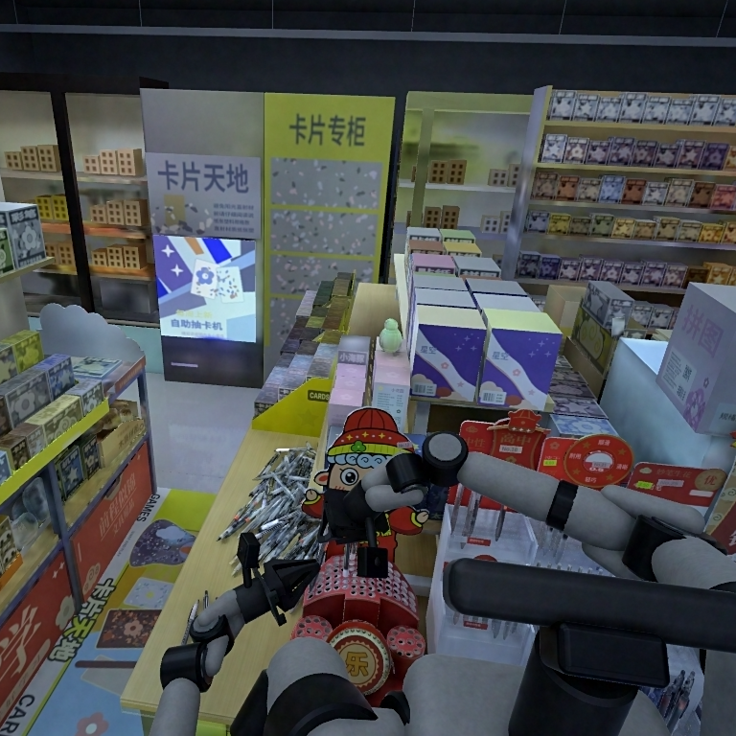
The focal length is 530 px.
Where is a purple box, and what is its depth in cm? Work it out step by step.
Position in the image: (448, 359)
Edges: (442, 398), (451, 307)
Apparent size = √((451 - 442)² + (398 - 307)²) = 91 px
True size ≈ 20.3 cm
Depth = focal length · true size / apparent size = 530 · 20.3 / 91 = 118.2 cm
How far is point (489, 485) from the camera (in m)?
0.710
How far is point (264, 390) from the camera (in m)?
1.877
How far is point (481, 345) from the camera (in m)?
1.075
